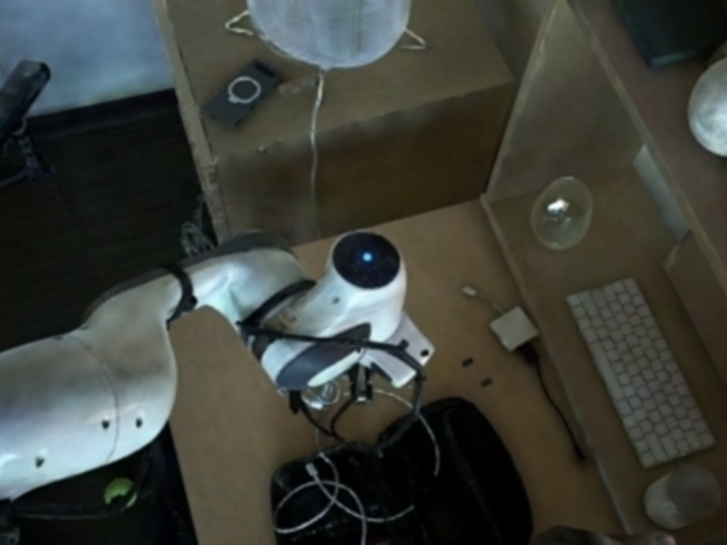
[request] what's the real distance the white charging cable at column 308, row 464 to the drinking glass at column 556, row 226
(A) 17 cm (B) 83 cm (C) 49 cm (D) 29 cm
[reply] C
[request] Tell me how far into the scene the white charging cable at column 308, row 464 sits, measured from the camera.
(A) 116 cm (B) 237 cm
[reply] A
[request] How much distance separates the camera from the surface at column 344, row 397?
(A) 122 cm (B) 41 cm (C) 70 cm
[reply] A
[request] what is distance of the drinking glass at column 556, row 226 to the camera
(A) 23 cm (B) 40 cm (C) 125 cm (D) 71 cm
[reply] C
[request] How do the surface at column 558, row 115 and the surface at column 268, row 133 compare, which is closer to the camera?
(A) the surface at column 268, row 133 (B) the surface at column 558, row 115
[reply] B
